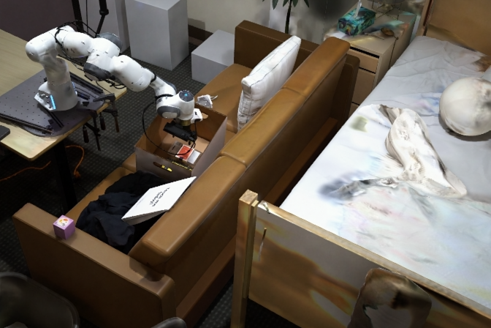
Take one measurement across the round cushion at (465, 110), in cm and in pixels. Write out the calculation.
Real size ≈ 28.5 cm
Opposite edges: (465, 77), (465, 135)
Size in the image = 135 - 77 = 58 px
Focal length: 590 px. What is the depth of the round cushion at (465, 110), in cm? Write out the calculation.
Depth = focal length × real size / size in the image = 590 × 28.5 / 58 = 289.9 cm
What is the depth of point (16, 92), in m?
3.08
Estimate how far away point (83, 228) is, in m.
2.68
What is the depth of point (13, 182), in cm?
370.7
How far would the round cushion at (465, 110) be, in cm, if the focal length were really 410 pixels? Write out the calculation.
Depth = focal length × real size / size in the image = 410 × 28.5 / 58 = 201.5 cm
